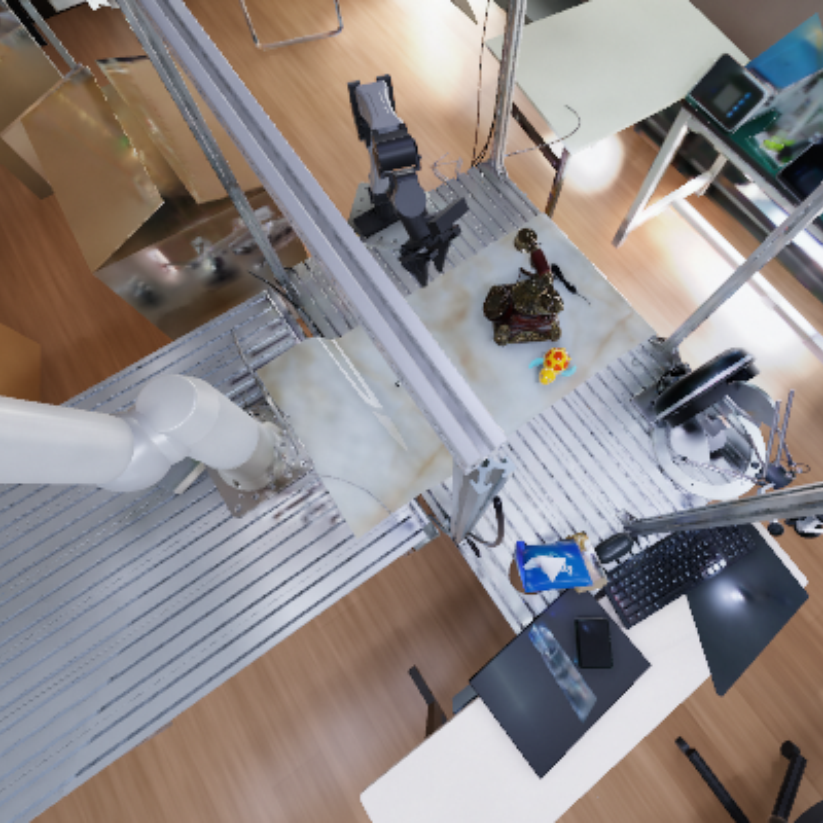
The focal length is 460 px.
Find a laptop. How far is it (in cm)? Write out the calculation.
Position in the image: (523, 692)
Edge pixels: (503, 730), (617, 624)
Size in the image = sqrt((617 - 503)**2 + (730 - 624)**2) = 156 px
True size ~ 33.9 cm
Distance = focal length * true size / size in the image = 460 * 33.9 / 156 = 100.0 cm
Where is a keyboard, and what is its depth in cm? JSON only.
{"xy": [675, 560], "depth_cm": 110.2}
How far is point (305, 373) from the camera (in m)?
1.183
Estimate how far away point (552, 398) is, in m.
1.247
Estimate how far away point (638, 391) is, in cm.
125.3
